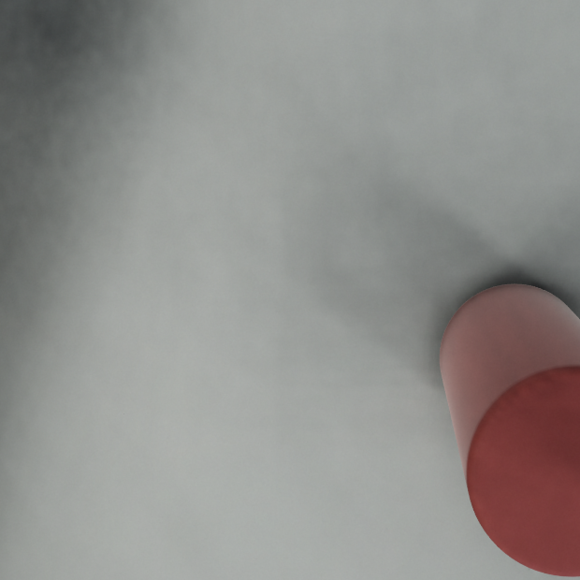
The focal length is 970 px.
- Is the arm lined up on the red cylinder, give or take 4 cm? (yes/no)
- yes
- The spot at (201,477) right of the gripper? (yes/no)
- no
- If the end effector travels 10 cm straight along where it's pointed, does it stop short of the spot at (201,477)? (yes/no)
- no
- Estimate the straight-line distance from the gripper tips to the spot at (369,333). (Unit: cm)
- about 7.8 cm
- how far forward along the tool axis is the red cylinder relative to the finger tips
(Unit: cm)
- about 1.7 cm
